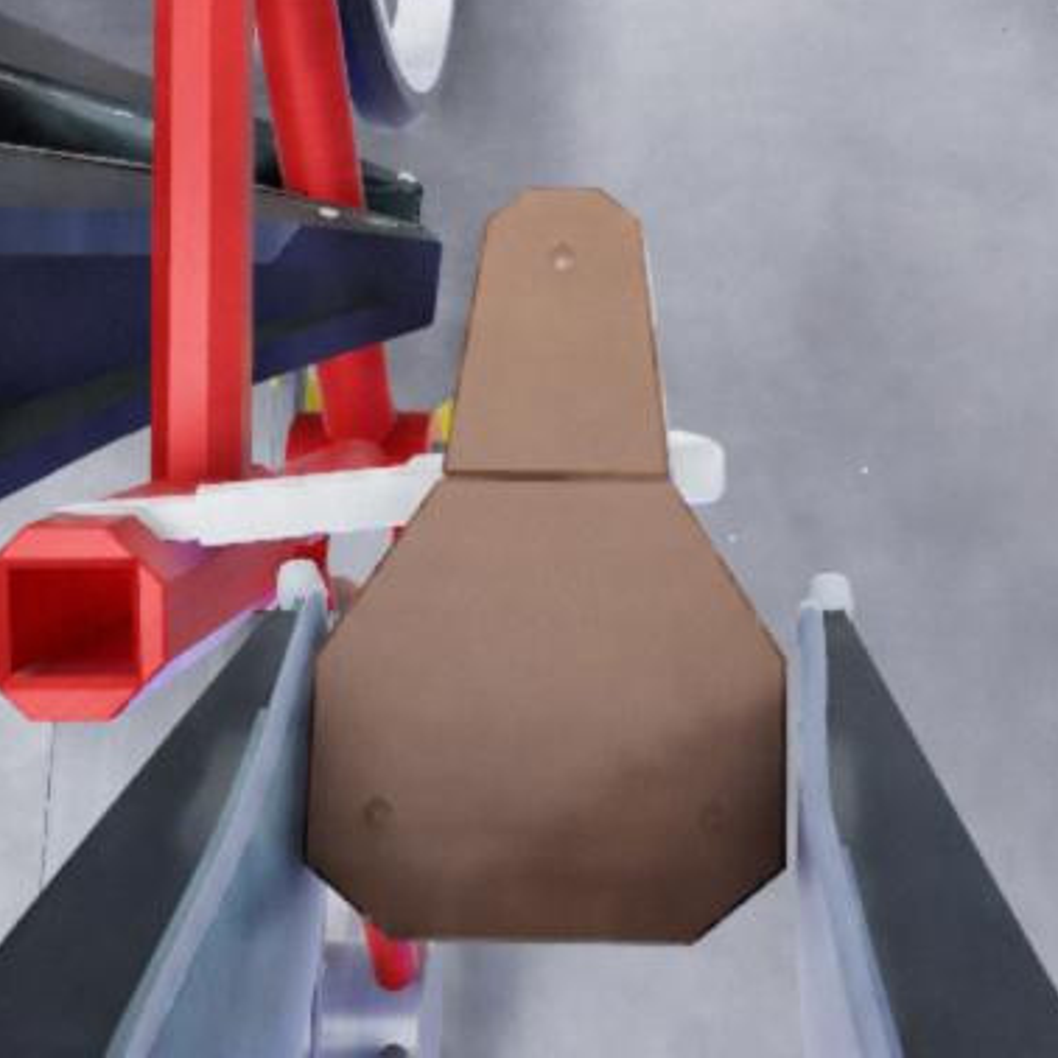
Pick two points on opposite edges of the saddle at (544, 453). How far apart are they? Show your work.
Real span ≈ 4.2 cm
Endpoints: (544, 188), (544, 943)
Span in pixels = 943 - 188 = 755 px
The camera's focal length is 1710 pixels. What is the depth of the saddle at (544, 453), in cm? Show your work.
Depth = focal length × real span / span in pixels = 1710 × 4.2 / 755 = 9.5 cm
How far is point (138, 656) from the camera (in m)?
0.121
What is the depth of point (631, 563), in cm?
9.4
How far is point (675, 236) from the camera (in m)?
0.270
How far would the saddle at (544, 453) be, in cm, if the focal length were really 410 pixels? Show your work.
Depth = focal length × real span / span in pixels = 410 × 4.2 / 755 = 2.3 cm
